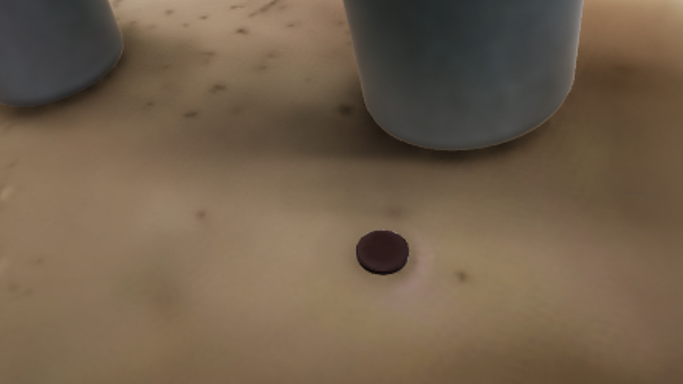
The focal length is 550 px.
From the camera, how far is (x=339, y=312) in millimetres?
129

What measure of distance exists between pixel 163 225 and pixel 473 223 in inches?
3.29

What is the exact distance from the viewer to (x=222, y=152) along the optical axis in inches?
6.72

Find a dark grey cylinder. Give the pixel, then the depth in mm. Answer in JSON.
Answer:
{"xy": [53, 20], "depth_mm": 178}

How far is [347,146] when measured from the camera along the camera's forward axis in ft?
0.553

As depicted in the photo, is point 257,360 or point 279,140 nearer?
point 257,360

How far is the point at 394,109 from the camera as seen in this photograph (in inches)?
6.12

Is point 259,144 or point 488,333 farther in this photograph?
point 259,144

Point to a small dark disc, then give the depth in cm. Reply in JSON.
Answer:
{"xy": [377, 257], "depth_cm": 13.6}

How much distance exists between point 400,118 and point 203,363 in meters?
0.083

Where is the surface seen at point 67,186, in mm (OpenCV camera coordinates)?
(-87, -2, 165)

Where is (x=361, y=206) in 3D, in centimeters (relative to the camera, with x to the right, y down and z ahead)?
(0.5, 0.4, 15.1)

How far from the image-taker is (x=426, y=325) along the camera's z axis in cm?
12.6

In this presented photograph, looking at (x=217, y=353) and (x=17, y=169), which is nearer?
(x=217, y=353)

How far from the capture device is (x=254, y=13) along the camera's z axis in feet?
0.754

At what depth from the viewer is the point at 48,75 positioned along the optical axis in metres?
0.187

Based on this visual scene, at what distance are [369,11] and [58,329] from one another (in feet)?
0.361

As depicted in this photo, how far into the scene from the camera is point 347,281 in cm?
13.5

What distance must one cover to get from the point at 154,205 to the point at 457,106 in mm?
89
